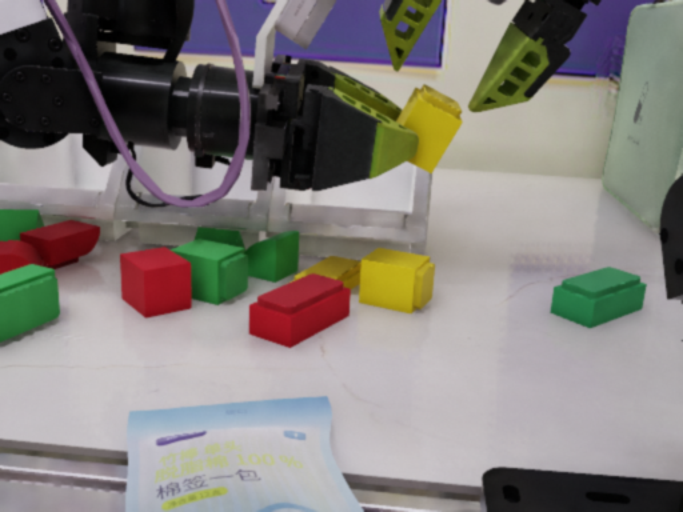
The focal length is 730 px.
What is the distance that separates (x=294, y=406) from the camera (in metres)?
0.36

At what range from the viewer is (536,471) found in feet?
0.93

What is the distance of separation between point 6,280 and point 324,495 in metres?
0.25

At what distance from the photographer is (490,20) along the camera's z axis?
3.105 ft

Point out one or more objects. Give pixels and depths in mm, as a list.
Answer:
- long green toy brick (599,294): 482 mm
- rounded green toy brick (263,264): 536 mm
- large red toy brick (284,308): 430 mm

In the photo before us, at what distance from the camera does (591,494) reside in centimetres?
27.3

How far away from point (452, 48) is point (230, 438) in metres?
0.77

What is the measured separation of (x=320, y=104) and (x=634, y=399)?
241mm

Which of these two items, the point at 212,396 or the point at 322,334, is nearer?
the point at 212,396

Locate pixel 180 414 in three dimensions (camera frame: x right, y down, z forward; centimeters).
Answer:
(-7.7, 7.6, 35.2)

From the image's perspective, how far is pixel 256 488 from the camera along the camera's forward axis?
0.866ft

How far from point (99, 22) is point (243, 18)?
55.7 cm

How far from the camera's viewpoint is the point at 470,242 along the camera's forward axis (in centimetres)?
66.0

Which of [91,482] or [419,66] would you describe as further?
[419,66]

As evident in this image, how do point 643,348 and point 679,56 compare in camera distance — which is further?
point 679,56

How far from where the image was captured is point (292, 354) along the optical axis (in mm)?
424

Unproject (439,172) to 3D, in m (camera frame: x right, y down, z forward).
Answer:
(0.128, -0.109, 0.961)

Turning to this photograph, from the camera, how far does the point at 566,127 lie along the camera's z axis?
0.98 meters
